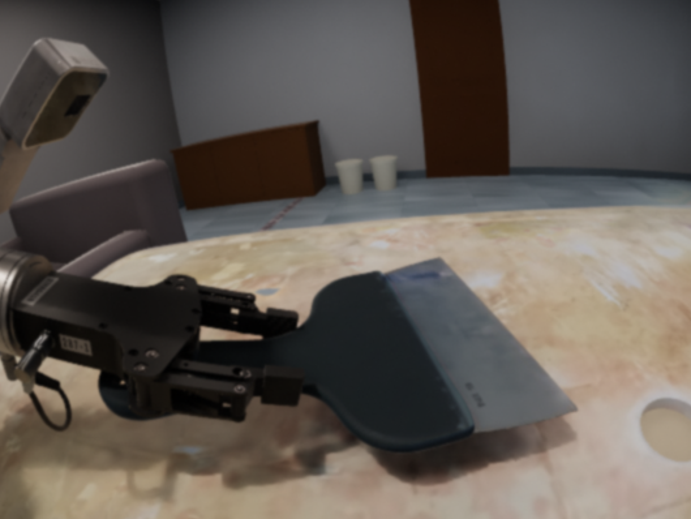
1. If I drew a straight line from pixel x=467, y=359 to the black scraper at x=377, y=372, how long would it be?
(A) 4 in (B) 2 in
(B)
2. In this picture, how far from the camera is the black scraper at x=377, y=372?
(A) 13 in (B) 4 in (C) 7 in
(C)
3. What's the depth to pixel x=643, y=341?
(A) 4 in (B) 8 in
(B)
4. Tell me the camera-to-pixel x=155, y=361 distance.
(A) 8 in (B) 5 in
(B)
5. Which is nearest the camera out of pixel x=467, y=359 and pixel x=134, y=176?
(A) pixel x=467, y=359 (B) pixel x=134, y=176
(A)
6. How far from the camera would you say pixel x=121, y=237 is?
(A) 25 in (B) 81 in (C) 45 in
(C)
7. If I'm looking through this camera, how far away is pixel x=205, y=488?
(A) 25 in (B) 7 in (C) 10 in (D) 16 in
(B)
